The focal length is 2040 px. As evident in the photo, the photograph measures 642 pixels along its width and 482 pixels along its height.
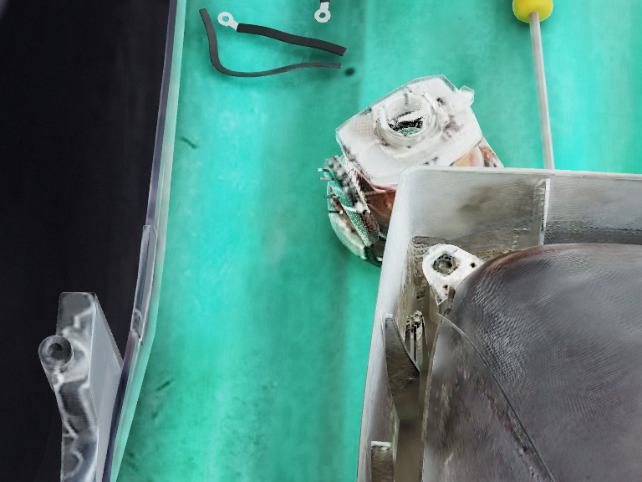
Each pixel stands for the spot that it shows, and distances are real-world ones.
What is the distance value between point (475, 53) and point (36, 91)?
27.0cm

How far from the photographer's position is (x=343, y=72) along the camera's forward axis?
3.856ft

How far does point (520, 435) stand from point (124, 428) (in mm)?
207

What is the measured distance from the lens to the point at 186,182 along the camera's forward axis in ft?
3.733

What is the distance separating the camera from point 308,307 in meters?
1.092

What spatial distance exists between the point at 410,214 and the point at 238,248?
5.55 inches

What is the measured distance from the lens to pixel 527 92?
1.156 metres

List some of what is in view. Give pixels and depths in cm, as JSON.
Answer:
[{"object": "curved black strip", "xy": [204, 15], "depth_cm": 118.6}, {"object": "yellow handled screwdriver", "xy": [527, 12], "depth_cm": 116.8}, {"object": "short black wire", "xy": [281, 35], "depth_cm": 118.3}]

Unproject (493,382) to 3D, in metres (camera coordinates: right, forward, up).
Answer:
(0.075, 0.890, -0.061)

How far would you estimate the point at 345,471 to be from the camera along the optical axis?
1.033 m

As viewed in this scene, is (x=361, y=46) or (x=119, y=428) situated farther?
(x=361, y=46)

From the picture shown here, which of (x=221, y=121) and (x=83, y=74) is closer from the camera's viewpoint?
(x=83, y=74)

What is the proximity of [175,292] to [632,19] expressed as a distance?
1.024 ft

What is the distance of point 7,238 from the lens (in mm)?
1085

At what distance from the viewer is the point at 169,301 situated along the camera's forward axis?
1.095 metres

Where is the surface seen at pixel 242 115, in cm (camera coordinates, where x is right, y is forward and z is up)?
(-4.5, 116.4, 7.2)

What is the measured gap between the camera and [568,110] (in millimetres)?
1144

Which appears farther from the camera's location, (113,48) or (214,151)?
(214,151)
